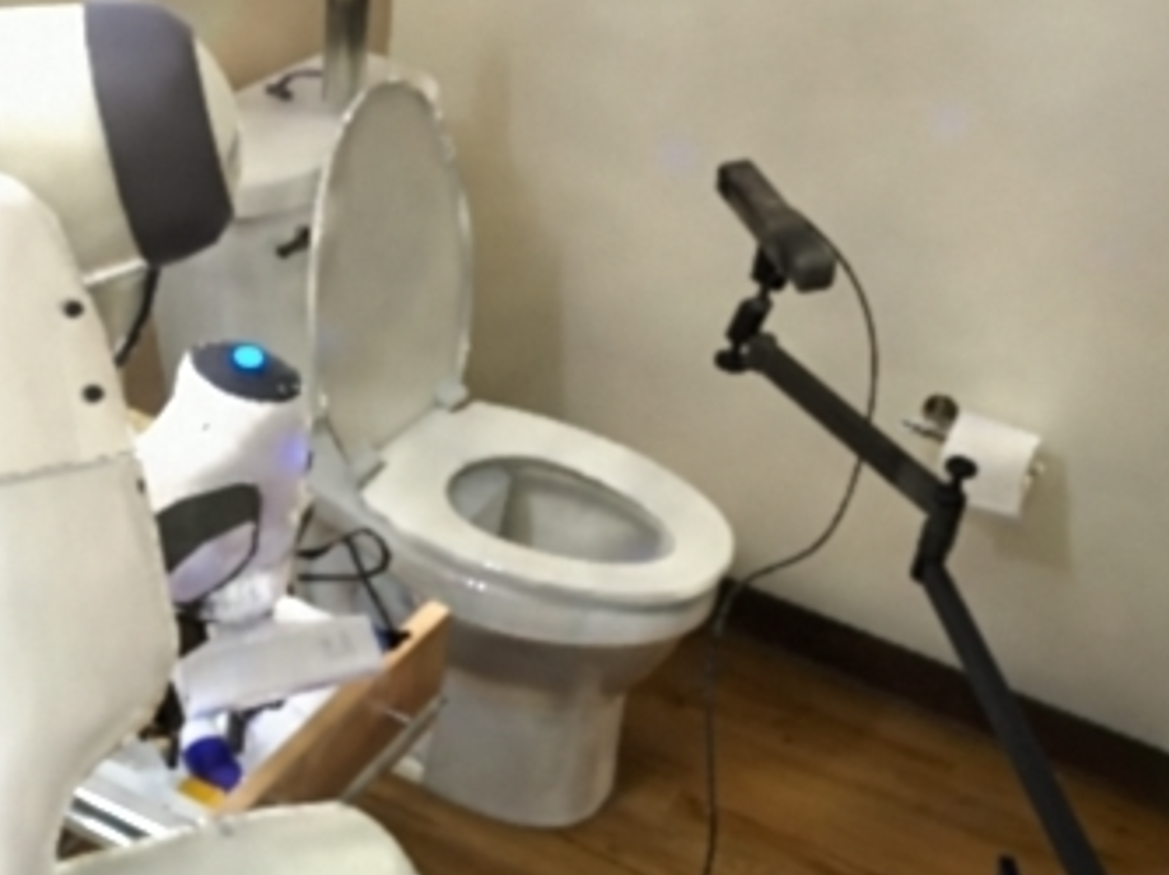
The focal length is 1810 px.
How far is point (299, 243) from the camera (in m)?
2.026
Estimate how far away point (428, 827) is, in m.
2.340
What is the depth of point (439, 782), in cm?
238.1
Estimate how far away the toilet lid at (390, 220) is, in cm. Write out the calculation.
True size ≈ 44.0 cm
Edges: (390, 81), (390, 444)
Apparent size = 444 − 81 = 363 px
Depth = focal length × true size / apparent size = 1810 × 44.0 / 363 = 219.4 cm
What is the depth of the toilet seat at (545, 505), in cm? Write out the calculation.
True size ≈ 45.1 cm
Edges: (382, 451), (727, 566)
Apparent size = √((727 − 382)² + (566 − 451)²) = 364 px
Depth = focal length × true size / apparent size = 1810 × 45.1 / 364 = 224.3 cm
